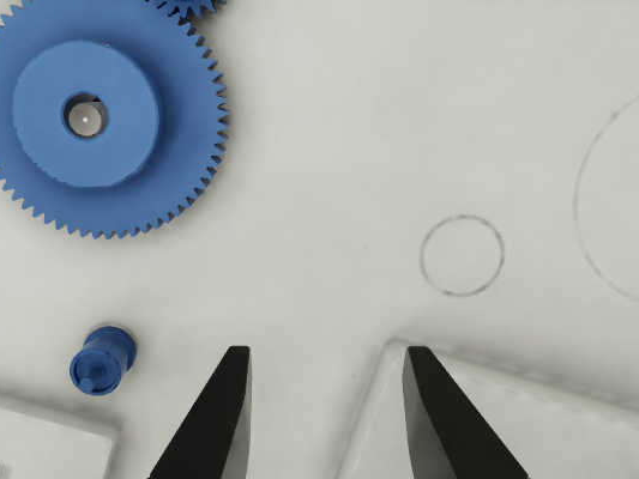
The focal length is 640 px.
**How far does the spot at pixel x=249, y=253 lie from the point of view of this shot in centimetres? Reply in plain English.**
Looking through the camera, the spot at pixel x=249, y=253 is about 17.1 cm away.

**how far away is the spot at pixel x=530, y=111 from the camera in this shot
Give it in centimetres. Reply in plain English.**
From the lens, the spot at pixel x=530, y=111 is about 16.5 cm away.

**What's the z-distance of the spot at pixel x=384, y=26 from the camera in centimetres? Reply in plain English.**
Seen from the camera, the spot at pixel x=384, y=26 lies at a depth of 15.9 cm.

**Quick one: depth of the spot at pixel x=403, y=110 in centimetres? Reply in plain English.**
From the viewpoint of this photo, the spot at pixel x=403, y=110 is 16.4 cm away.

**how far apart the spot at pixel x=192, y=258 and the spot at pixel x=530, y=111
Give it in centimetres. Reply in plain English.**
The 3D distance between the spot at pixel x=192, y=258 and the spot at pixel x=530, y=111 comes to 9.6 cm.

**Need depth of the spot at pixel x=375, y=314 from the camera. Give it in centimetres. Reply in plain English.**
Looking through the camera, the spot at pixel x=375, y=314 is about 17.6 cm away.

